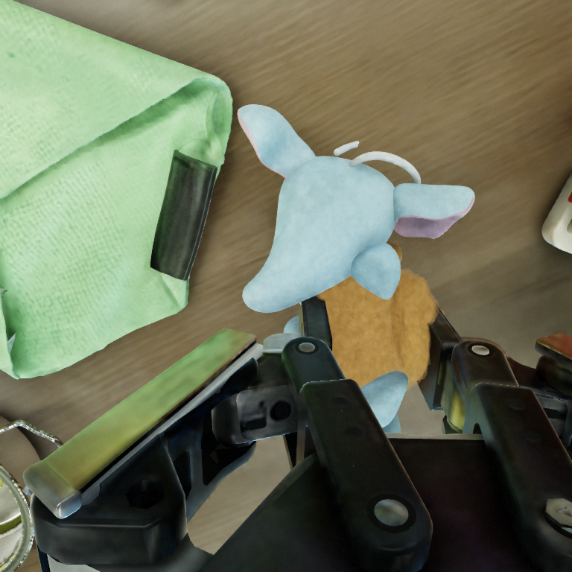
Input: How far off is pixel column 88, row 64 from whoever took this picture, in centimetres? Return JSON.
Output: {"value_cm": 16.9}
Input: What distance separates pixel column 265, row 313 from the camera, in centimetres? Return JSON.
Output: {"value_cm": 22.3}
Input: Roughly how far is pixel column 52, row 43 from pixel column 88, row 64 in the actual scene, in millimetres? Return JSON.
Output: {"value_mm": 12}
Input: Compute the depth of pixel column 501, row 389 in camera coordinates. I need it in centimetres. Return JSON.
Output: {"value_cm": 10.1}
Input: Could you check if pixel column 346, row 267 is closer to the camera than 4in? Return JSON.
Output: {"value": false}
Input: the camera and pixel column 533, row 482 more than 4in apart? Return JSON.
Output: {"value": false}
